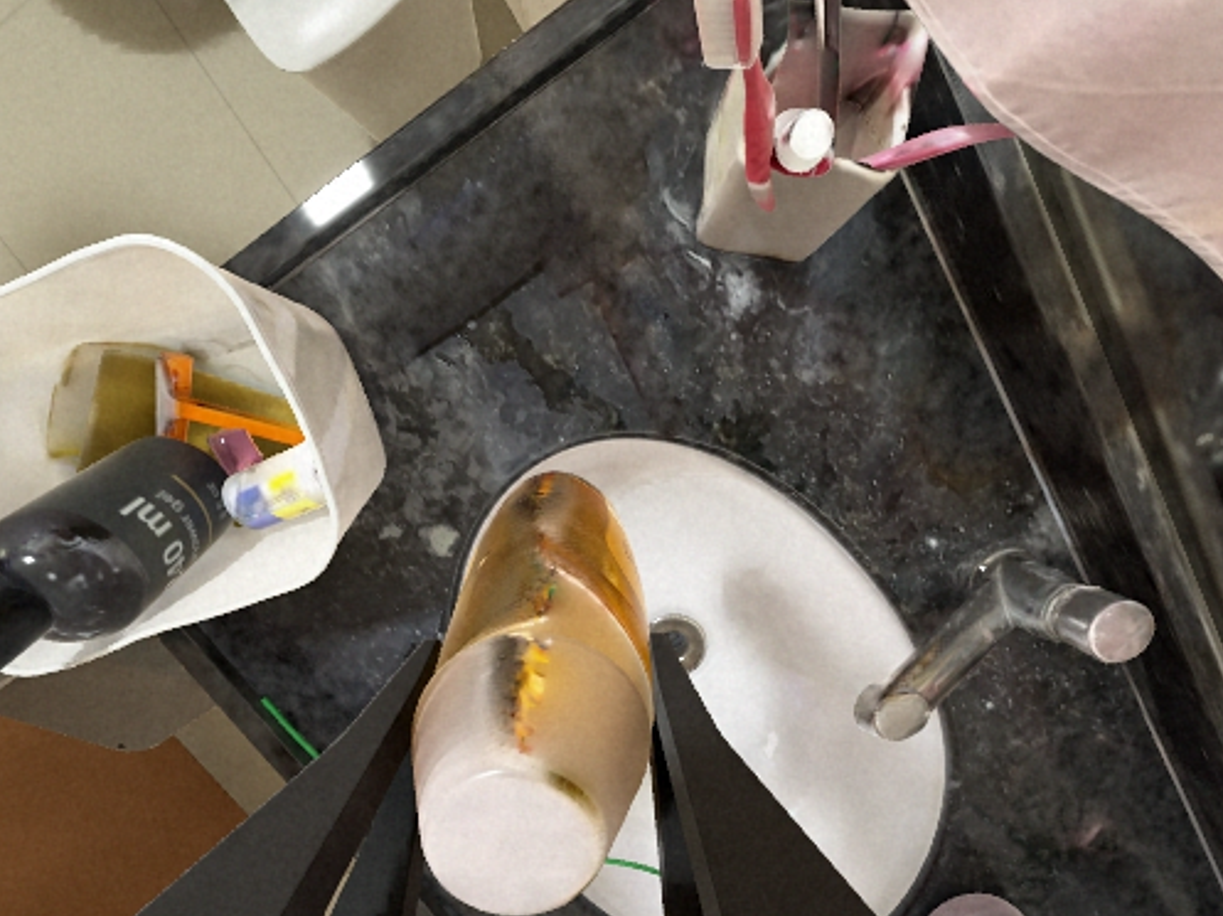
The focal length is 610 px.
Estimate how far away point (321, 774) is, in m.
0.090
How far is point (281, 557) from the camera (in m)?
0.280
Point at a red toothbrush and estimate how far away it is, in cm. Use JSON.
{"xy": [759, 107], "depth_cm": 18.0}
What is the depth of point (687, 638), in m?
0.534
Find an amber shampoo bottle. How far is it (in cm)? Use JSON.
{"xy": [574, 570], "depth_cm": 12.3}
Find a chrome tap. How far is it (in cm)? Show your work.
Position in the image: (1010, 572)
Endpoints: (893, 740), (1051, 569)
Span in the image = sqrt((1051 - 893)^2 + (740 - 569)^2) = 233 px
Physical span ≈ 12.2 cm
Depth = focal length * physical span / span in the image = 610 * 12.2 / 233 = 31.9 cm
